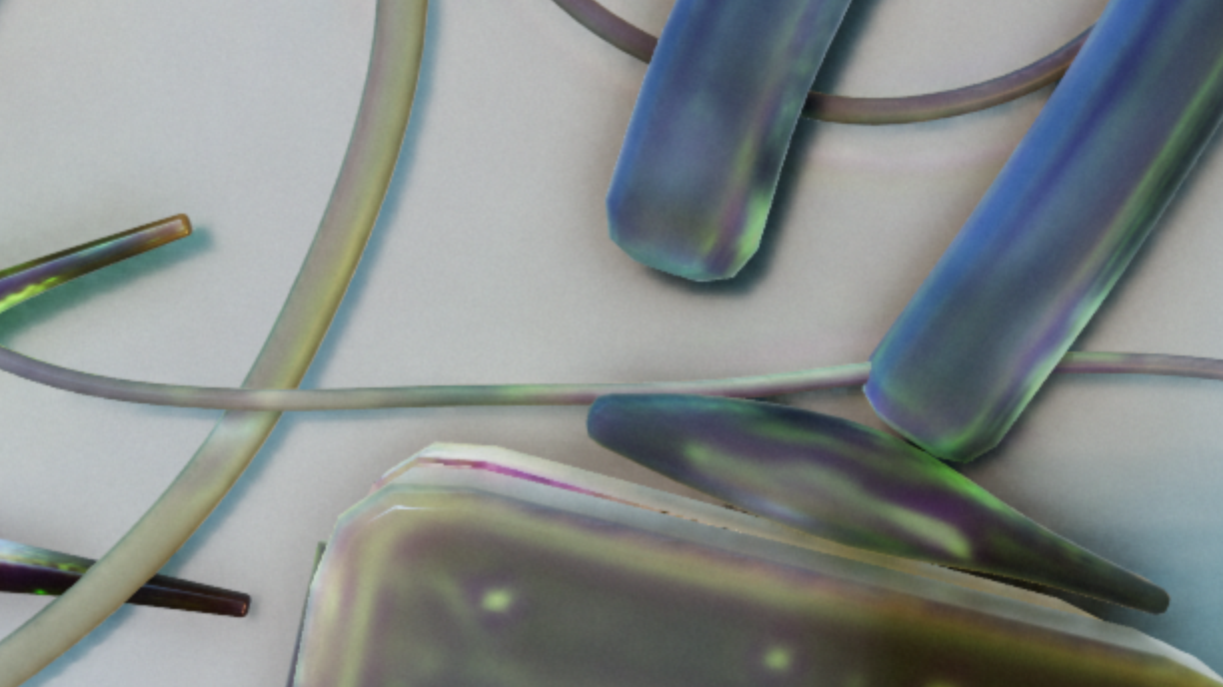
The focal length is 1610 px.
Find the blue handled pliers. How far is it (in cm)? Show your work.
Location: (1054, 222)
Edge pixels: (1045, 105), (1173, 195)
Apparent span = sqrt((1173 - 1045)^2 + (195 - 105)^2) = 156 px
True span ≈ 1.6 cm
Depth = focal length * true span / apparent span = 1610 * 1.6 / 156 = 16.5 cm
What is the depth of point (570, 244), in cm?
17.4
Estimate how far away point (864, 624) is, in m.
0.148
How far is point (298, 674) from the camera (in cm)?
15.1
